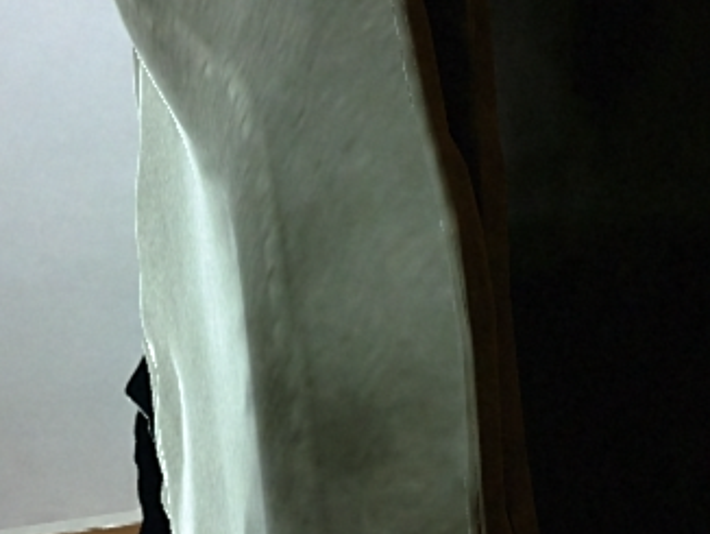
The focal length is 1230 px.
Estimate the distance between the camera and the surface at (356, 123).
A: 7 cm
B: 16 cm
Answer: A: 7 cm
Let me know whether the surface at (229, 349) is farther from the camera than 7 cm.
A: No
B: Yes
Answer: B: Yes
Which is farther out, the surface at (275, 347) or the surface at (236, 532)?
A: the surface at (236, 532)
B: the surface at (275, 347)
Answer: A: the surface at (236, 532)
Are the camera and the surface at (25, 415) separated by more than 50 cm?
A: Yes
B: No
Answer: A: Yes
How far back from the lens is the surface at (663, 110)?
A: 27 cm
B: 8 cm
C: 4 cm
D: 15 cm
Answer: D: 15 cm
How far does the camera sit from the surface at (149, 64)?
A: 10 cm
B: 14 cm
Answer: A: 10 cm
